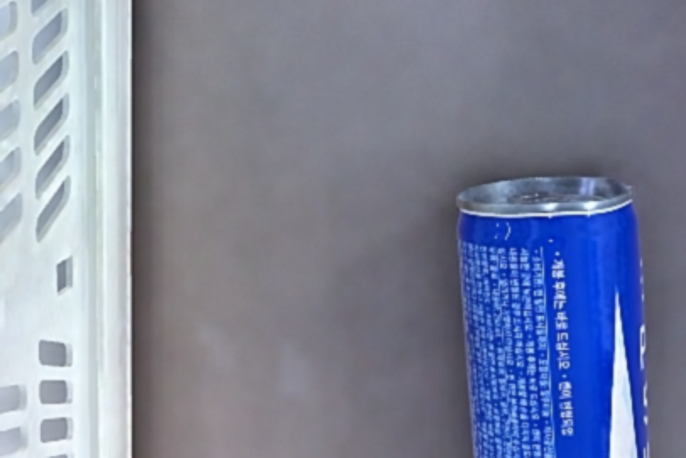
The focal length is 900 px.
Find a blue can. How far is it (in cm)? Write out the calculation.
Location: (561, 416)
Edges: (471, 421), (647, 408)
Apparent size = √((647 - 471)² + (421 - 408)²) = 176 px
Real size ≈ 5.0 cm
Depth = focal length × real size / apparent size = 900 × 5.0 / 176 = 25.6 cm
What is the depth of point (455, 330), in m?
0.295
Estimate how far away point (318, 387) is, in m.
0.299
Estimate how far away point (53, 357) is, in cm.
29.0
